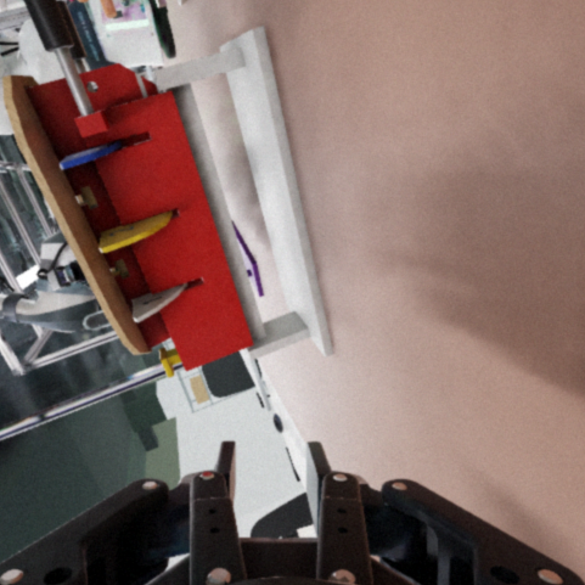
sideways and vertical correction to aim the gripper at the surface at column 418, row 299? Give it in centimetres.

right: 9.0; up: 7.2

How far past the fingertips, in the pointing direction, is the white slab at column 153, row 303? Give it in centimetres. Just the number.

23.2

How far should I advance the hand so its fingertips are level with the deck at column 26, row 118? Give it in centimetres. Just the number.

13.4

